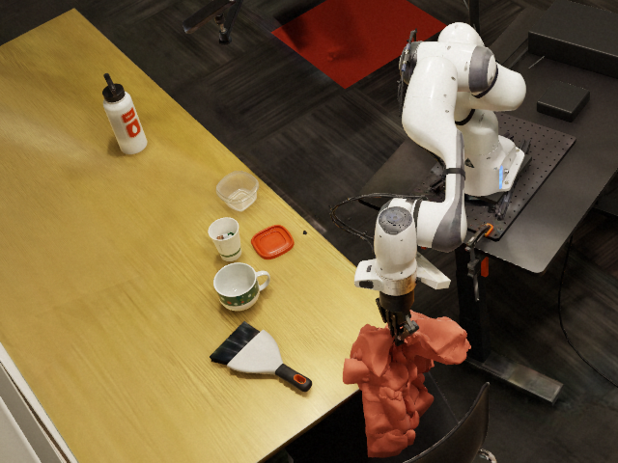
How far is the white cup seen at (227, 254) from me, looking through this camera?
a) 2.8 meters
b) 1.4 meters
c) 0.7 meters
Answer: a) 2.8 meters
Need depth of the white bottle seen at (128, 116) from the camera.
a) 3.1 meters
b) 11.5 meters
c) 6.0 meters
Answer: a) 3.1 meters
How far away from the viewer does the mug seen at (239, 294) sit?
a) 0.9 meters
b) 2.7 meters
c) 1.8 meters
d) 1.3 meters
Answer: b) 2.7 meters
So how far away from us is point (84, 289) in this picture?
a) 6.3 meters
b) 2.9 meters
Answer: b) 2.9 meters
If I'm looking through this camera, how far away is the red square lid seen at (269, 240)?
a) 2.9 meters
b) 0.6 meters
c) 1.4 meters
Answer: a) 2.9 meters
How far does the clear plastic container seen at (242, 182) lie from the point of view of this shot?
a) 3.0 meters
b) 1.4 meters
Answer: a) 3.0 meters
